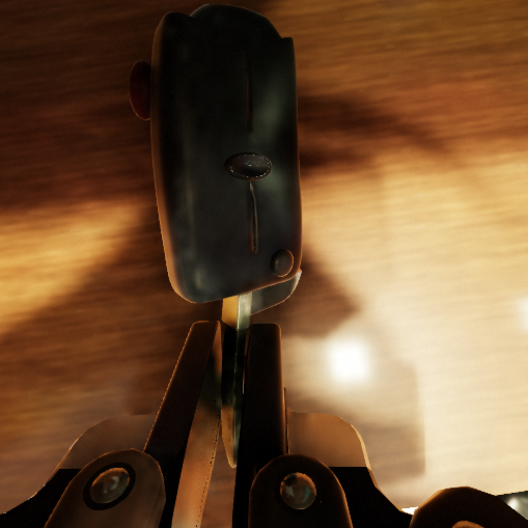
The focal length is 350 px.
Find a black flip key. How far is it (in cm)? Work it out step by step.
Location: (239, 222)
Edges: (209, 4), (228, 458)
Size in pixels = sqrt((228 - 209)^2 + (458 - 4)^2) = 454 px
True size: about 9.8 cm
Distance = focal length * true size / size in pixels = 350 * 9.8 / 454 = 7.6 cm
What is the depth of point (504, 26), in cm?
10.1
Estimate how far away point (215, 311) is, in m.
0.09
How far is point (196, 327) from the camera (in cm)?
7.9
